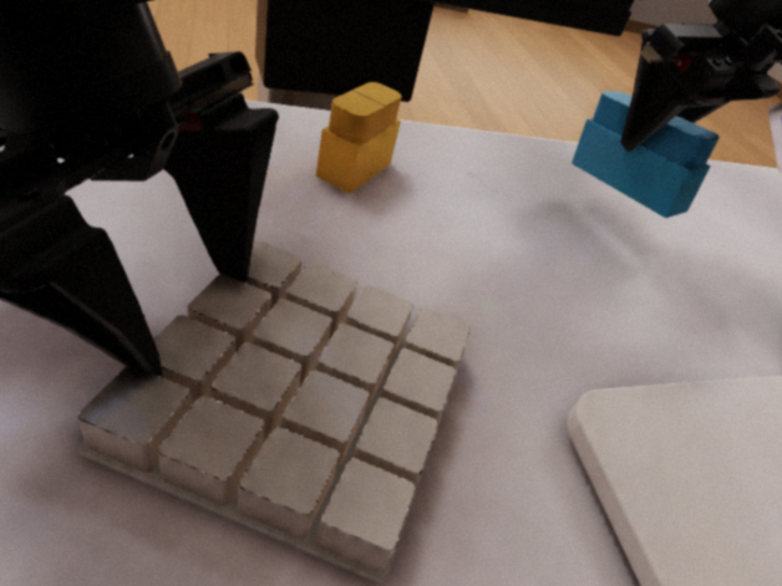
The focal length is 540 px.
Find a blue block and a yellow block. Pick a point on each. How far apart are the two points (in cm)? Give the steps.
Blue block: at (659, 181), depth ≈ 38.4 cm
Yellow block: at (343, 151), depth ≈ 36.5 cm
Difference across the image ≈ 22.3 cm
Depth difference = 38.4 − 36.5 = 1.9 cm
Distance = √(difference across the image² + depth difference²) = √(22.3² + 1.9²) = 22.4 cm
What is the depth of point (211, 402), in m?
0.211
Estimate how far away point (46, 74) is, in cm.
15.3
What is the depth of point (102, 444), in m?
0.200
